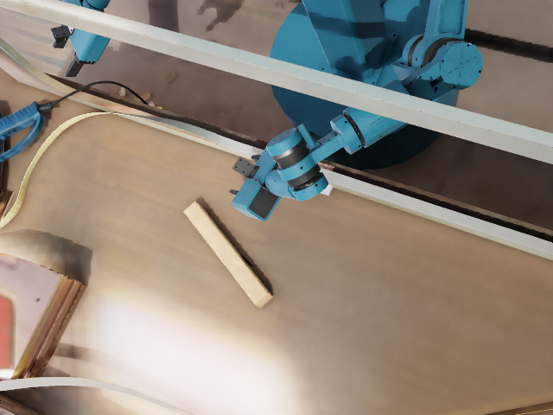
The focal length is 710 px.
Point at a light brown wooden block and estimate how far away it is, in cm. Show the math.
Pixel: (232, 262)
Endpoints: (189, 205), (266, 303)
Span in pixels = √((266 − 189)² + (303 − 205)²) = 125 px
Physical span ≈ 26.2 cm
Distance from the camera = focal length × physical span / span in pixels = 710 × 26.2 / 125 = 148.8 cm
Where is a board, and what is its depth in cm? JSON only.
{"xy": [51, 317], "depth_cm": 141.0}
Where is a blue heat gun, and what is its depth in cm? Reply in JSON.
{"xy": [31, 113], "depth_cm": 163.3}
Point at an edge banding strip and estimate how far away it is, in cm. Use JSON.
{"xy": [17, 206], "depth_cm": 161.0}
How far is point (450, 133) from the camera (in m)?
0.943
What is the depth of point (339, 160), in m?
2.192
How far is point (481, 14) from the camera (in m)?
2.349
